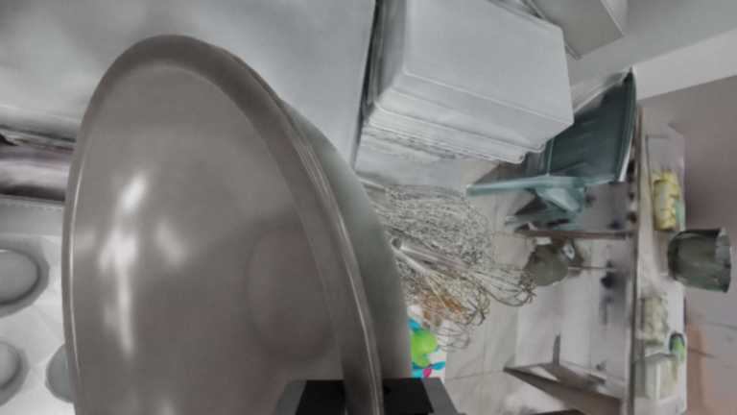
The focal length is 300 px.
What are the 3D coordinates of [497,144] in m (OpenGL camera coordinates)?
(0.166, 0.081, -0.391)

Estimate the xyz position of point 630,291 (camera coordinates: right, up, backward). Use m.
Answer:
(1.166, -0.373, -1.352)

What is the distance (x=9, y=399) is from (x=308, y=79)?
0.356m

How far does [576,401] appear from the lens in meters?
1.443

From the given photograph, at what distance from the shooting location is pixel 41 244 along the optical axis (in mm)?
241

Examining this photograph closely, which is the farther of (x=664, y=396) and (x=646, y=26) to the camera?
(x=664, y=396)

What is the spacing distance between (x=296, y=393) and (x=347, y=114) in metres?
0.302

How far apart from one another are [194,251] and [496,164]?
184.9 cm

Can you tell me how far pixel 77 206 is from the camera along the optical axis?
0.194 meters

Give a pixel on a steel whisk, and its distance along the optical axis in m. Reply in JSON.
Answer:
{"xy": [451, 263], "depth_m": 0.371}

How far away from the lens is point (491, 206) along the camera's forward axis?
1788 millimetres

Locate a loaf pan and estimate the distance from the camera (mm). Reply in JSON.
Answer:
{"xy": [445, 48], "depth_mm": 312}

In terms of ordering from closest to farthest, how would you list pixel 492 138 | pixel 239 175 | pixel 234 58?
pixel 234 58
pixel 239 175
pixel 492 138

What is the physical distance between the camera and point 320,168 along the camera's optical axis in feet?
0.255

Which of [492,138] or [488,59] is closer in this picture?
[488,59]

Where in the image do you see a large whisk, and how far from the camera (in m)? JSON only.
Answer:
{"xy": [384, 222], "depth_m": 0.369}

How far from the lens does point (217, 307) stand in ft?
0.763

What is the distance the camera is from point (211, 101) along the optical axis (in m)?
0.156

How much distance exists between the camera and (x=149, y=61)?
0.401 feet

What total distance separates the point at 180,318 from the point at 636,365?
1772 millimetres
